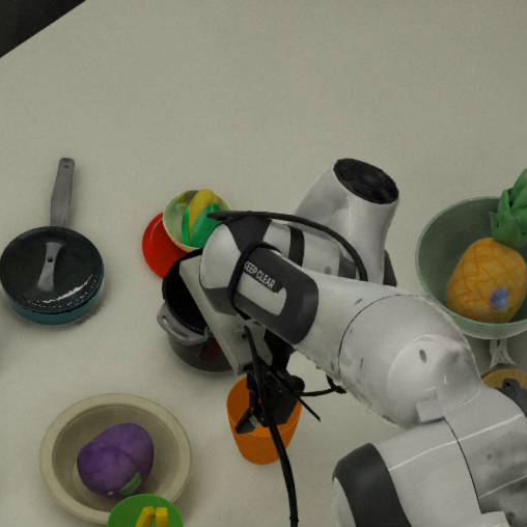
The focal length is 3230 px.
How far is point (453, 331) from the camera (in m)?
2.731
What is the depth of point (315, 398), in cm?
343.1
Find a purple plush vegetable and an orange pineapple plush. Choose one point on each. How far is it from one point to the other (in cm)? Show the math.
Purple plush vegetable: at (125, 473), depth ≈ 331.3 cm
Orange pineapple plush: at (484, 288), depth ≈ 341.2 cm
Gap in the image plane ≈ 42.2 cm
Depth gap = 341.2 − 331.3 = 9.9 cm
Straight-line distance = √(gap in the image plane² + depth gap²) = √(42.2² + 9.9²) = 43.3 cm
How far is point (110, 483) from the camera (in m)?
3.312
